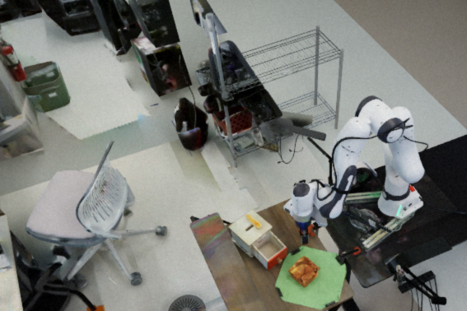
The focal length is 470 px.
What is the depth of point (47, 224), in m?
2.60
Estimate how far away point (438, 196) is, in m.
2.42
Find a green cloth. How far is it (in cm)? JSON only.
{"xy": [333, 267], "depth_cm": 218.9}
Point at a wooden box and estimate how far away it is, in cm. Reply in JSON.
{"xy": [241, 229], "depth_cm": 219.1}
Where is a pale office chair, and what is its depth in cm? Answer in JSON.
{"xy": [95, 220], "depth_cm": 252.4}
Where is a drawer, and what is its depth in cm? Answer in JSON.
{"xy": [276, 248], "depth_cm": 224.2}
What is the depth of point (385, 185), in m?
2.19
